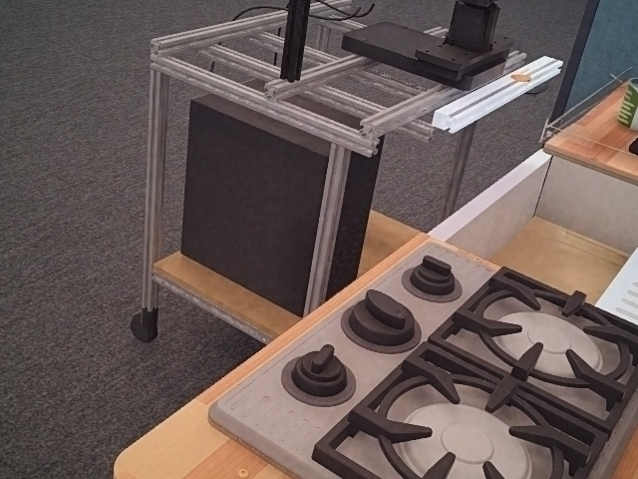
The spot at pixel (23, 396) and the knob near (377, 315): distance? A rough figure will do. Tell me briefly.
0.8 m
Please tell me the depth of the knob near (377, 315) as seen from the camera. A rough figure will do. Tell me briefly.
Maybe 0.6 m.
For this image, is the camera closer to the spot at pixel (23, 396) or not, when compared with the spot at pixel (562, 110)?
yes
How far is it from the spot at pixel (191, 219) over to the spot at pixel (193, 376)? A rough figure will do. Tell me briefly.
~0.3 m
How far are the spot at pixel (140, 393) and the spot at pixel (331, 305) from each other? A rough figure will do. Tell me briefly.
0.7 m or so.
